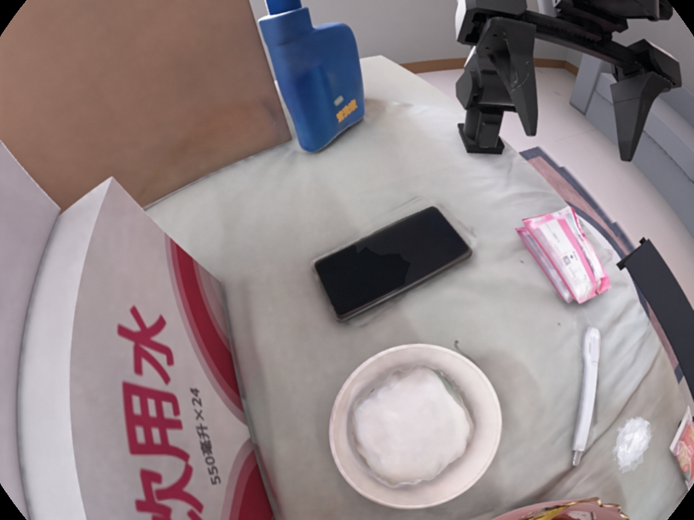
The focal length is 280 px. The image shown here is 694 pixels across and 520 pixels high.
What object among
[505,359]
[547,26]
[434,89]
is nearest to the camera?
[547,26]

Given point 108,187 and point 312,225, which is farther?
point 312,225

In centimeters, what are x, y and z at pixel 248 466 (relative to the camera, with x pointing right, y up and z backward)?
(-8.7, -18.2, -19.3)

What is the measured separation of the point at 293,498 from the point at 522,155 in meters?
1.412

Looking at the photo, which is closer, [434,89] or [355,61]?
[355,61]

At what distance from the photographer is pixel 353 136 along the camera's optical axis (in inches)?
17.32

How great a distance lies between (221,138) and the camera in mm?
405

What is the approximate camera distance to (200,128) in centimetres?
37.6

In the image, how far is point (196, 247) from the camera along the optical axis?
362mm

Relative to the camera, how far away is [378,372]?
205 millimetres

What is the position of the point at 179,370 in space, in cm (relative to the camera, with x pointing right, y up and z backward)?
(-12.6, -8.3, -17.7)

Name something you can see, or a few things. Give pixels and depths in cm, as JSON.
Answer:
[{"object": "crumpled plastic wrapper", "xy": [620, 430], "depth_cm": 15.3}, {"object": "phone", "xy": [381, 260], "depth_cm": 29.6}, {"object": "pink plastic packet", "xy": [553, 274], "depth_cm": 25.2}, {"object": "blue detergent bottle", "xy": [316, 89], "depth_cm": 34.0}]

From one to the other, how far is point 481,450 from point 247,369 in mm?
227

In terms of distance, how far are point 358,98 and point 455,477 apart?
495 millimetres

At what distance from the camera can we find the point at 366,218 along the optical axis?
1.125 feet

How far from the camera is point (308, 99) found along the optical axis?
1.131ft

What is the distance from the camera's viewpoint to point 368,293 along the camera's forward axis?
27.8 cm

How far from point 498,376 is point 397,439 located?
0.122 metres
